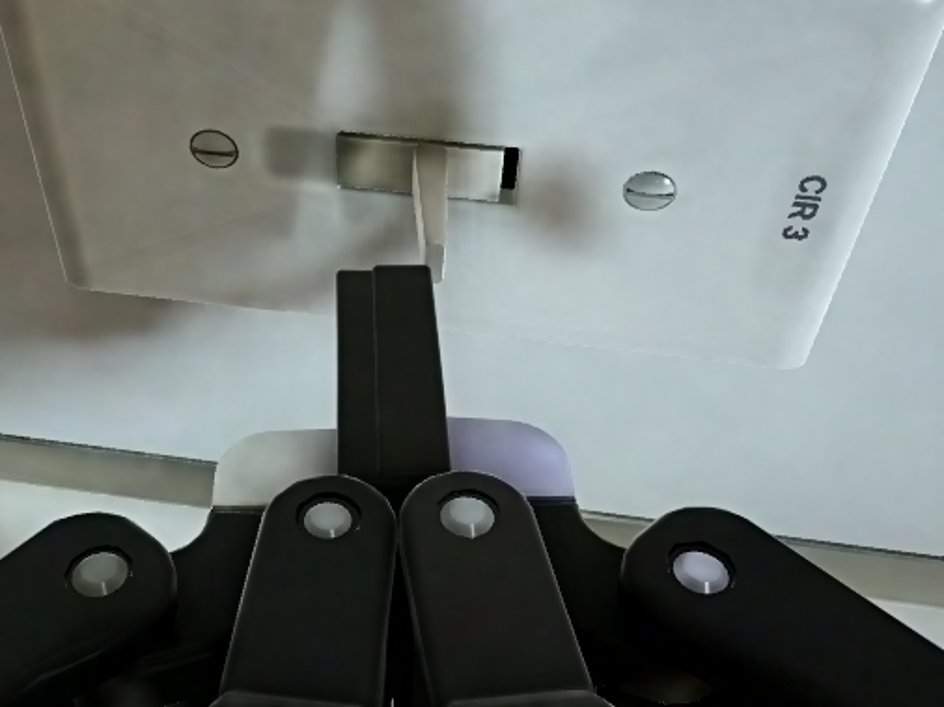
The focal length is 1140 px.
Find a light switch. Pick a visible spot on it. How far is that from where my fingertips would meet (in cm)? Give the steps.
Where the fingertips would meet: at (385, 331), depth ≈ 14.3 cm
Light switch: at (618, 129), depth ≈ 14.4 cm
Forward = object depth - fingertip depth = 14.4 - 14.3 = 0.1 cm
Right of the fingertips ≈ 3.0 cm
Down from the fingertips ≈ -2.5 cm
Distance = √(forward² + right² + down²) = √(0.1² + 3.0² + (-2.5)²) = 3.9 cm
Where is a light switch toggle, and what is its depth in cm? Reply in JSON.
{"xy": [430, 183], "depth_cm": 14.5}
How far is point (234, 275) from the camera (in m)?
0.174
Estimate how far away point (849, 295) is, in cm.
16.3
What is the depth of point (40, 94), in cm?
15.5
